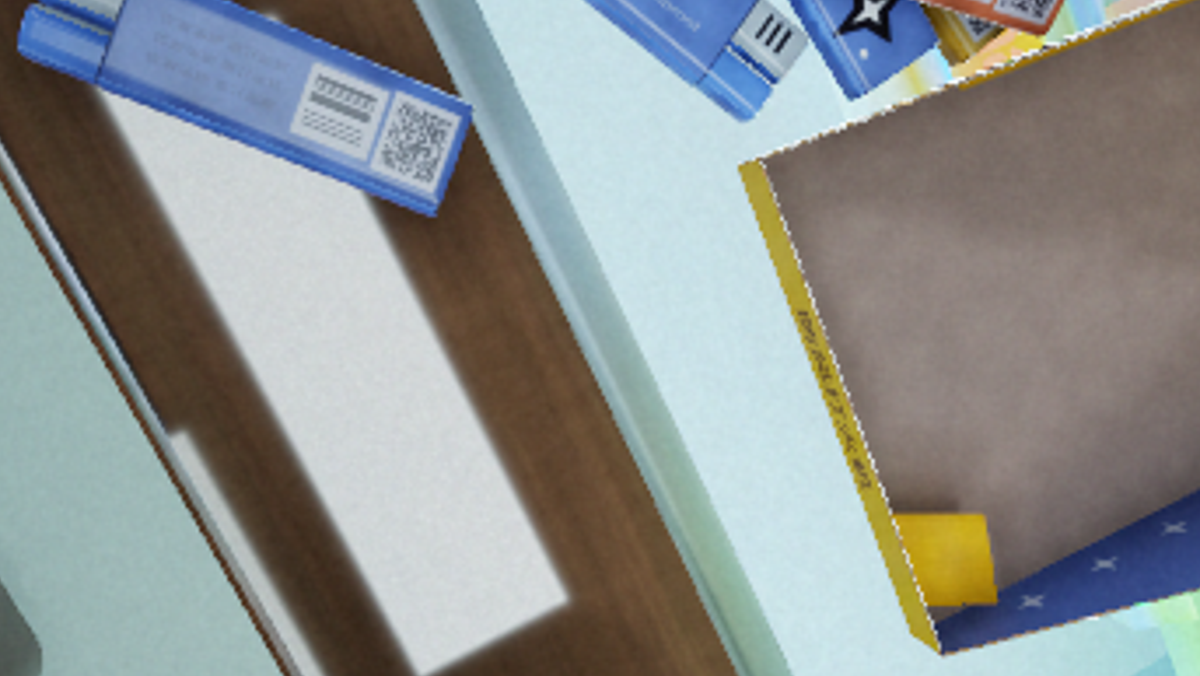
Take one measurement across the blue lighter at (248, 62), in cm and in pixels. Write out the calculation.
Real size ~ 2.5 cm
Opposite edges: (219, 136), (267, 18)
Size in the image = sqrt((267 - 219)**2 + (136 - 18)**2) = 127 px
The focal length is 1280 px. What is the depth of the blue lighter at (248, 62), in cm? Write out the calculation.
Depth = focal length * real size / size in the image = 1280 * 2.5 / 127 = 25.2 cm
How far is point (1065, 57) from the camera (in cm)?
31.9
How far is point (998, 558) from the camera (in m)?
0.33
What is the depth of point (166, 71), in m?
0.25
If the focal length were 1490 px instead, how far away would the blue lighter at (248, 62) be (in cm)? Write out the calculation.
Depth = focal length * real size / size in the image = 1490 * 2.5 / 127 = 29.3 cm
